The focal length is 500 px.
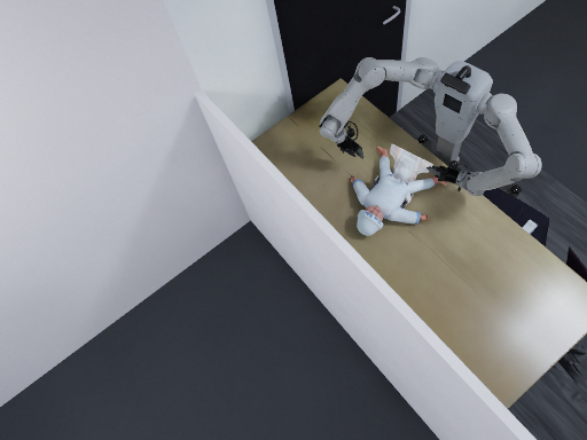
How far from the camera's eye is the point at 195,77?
2281 millimetres

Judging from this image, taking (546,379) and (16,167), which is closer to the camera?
(16,167)

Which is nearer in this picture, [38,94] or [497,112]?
[38,94]

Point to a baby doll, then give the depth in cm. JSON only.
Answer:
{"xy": [378, 202], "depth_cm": 249.1}

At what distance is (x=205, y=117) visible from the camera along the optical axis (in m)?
2.480

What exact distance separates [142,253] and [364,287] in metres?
1.536

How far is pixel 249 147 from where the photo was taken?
2171mm

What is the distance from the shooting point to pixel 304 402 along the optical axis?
9.615 ft

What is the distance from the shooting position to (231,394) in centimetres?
300.2

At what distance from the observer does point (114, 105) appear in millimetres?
2106

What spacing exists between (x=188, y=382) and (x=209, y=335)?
0.304m

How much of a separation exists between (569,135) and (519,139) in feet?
5.689

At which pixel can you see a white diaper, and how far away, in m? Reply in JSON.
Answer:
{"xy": [405, 164], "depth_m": 2.578}

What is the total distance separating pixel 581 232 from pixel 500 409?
6.699 feet

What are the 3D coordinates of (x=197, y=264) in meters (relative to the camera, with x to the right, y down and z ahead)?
(-0.649, 0.299, 3.416)

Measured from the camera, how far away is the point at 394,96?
11.805 feet

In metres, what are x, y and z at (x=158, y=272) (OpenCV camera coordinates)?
(-0.862, 0.334, 3.225)

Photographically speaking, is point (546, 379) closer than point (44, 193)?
No

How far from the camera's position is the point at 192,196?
2.890 metres
